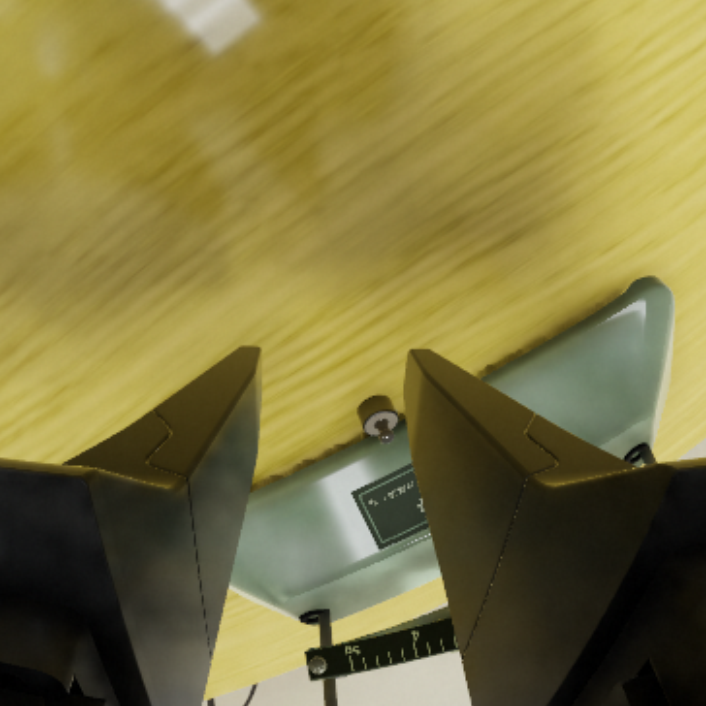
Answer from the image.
Input: distance camera pixel (128, 352)
A) 31.9 cm
B) 21.1 cm
C) 48.0 cm
D) 14.0 cm
Output: D
Input: distance camera pixel (16, 483)
A) 2.0 cm
B) 6.5 cm
C) 3.6 cm
Output: C
Input: distance camera pixel (173, 355)
A) 6.6 cm
B) 31.9 cm
C) 14.5 cm
D) 3.0 cm
Output: C
Input: distance camera pixel (355, 99)
A) 11.4 cm
B) 20.7 cm
Output: A
Input: distance camera pixel (683, 130)
A) 63.2 cm
B) 30.4 cm
C) 14.6 cm
Output: C
Input: distance camera pixel (249, 51)
A) 10.1 cm
B) 21.5 cm
Output: A
Input: Distance of pixel (255, 177) from the lens?
A) 12.0 cm
B) 23.5 cm
C) 6.1 cm
Output: A
